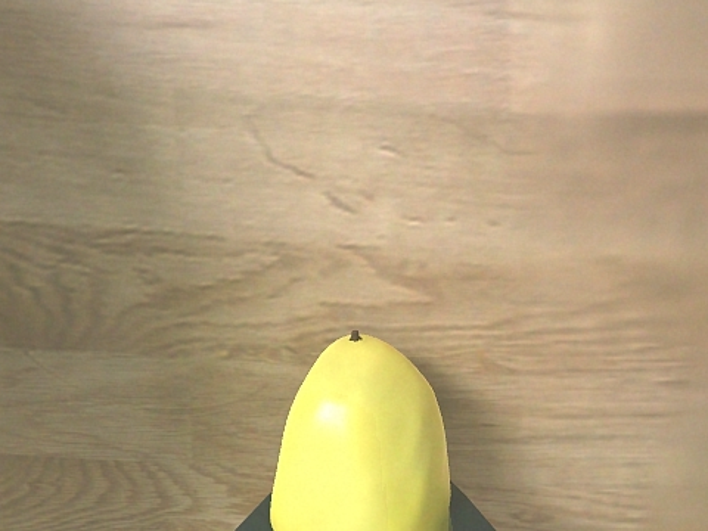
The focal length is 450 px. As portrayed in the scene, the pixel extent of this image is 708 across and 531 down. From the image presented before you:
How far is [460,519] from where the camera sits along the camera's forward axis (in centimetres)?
13.6

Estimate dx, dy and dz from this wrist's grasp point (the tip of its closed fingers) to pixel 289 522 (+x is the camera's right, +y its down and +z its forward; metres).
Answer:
(-0.023, -0.012, -0.038)

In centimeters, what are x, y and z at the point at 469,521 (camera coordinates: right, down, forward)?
(3.5, 7.8, 13.5)

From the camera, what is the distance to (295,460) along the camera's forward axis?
12.8cm

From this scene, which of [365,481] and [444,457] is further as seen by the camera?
[444,457]

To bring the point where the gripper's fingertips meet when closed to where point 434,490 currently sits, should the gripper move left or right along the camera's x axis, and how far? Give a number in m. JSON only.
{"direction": "right", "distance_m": 0.018}

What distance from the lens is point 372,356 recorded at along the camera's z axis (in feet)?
0.45

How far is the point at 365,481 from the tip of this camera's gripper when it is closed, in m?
0.05

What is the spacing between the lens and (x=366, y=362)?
134 mm

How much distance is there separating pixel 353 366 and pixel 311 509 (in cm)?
3.9

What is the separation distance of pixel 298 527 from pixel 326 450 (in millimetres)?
24

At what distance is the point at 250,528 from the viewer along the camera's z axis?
0.14 m

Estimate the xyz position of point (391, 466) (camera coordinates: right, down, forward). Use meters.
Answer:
(0.010, 0.055, 0.122)

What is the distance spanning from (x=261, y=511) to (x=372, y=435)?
0.05 meters

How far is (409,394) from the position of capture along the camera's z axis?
0.13 meters

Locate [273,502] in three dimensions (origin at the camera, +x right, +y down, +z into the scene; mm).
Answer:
(-24, 70, 135)

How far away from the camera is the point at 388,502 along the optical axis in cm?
12.0

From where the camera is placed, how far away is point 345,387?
5.04 inches

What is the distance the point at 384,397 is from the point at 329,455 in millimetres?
21

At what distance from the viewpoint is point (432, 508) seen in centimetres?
13.1

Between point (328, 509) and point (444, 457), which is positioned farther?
point (444, 457)
